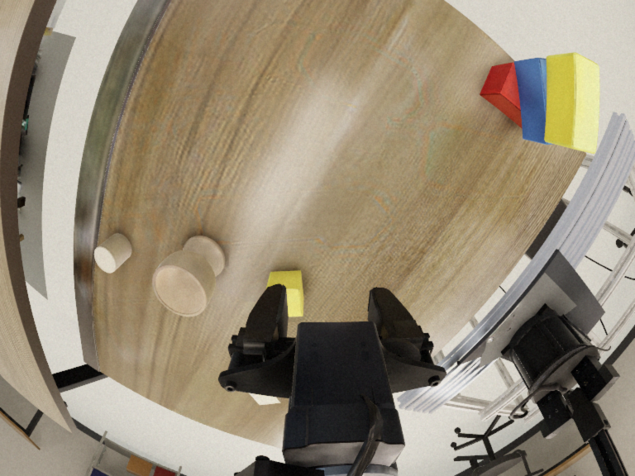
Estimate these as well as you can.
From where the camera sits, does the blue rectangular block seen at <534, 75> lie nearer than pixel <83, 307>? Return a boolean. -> true
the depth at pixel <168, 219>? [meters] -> 0.228 m
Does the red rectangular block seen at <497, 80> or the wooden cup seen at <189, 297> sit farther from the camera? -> the wooden cup
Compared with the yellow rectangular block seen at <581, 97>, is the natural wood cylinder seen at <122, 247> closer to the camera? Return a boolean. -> false
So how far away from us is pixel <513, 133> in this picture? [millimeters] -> 192 mm
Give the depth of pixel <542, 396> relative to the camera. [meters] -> 0.211 m
